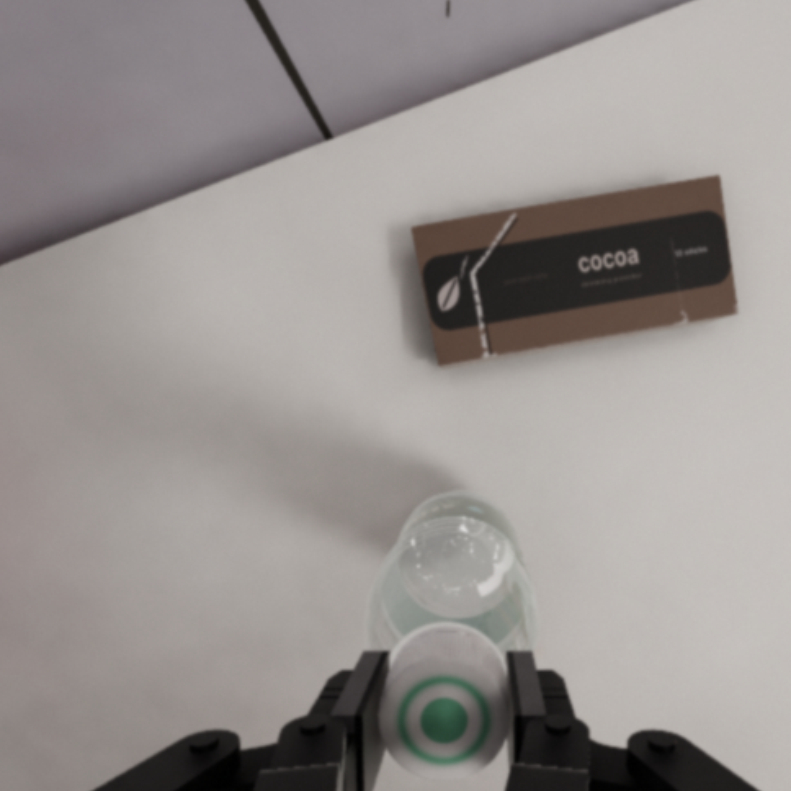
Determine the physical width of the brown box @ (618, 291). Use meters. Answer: 0.068
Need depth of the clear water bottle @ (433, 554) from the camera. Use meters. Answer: 0.191
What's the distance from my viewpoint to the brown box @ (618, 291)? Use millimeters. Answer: 307
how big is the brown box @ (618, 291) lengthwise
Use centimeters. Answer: 14.9
